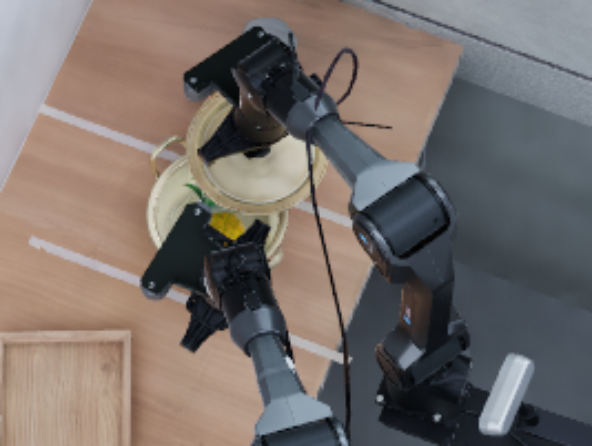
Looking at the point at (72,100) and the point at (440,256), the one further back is the point at (72,100).
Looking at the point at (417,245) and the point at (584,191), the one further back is the point at (584,191).
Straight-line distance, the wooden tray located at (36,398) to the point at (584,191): 0.85 meters.
